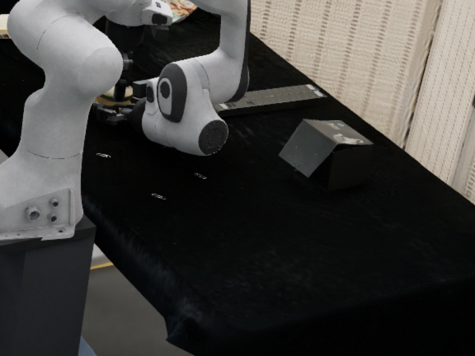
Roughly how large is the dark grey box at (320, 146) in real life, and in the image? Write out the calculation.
True span ~ 17.3 cm
Opposite edges: (295, 129), (365, 178)
Span in pixels = sqrt((365 - 295)**2 + (178 - 129)**2) = 85 px
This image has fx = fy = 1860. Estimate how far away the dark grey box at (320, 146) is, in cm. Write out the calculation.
Distance = focal length * true span / span in pixels = 1860 * 17.3 / 85 = 378.6 cm
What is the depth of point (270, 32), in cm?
433.2
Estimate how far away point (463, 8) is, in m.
4.077
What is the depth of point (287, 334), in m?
3.187
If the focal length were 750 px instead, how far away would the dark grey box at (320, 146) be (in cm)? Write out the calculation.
Distance = focal length * true span / span in pixels = 750 * 17.3 / 85 = 152.6 cm
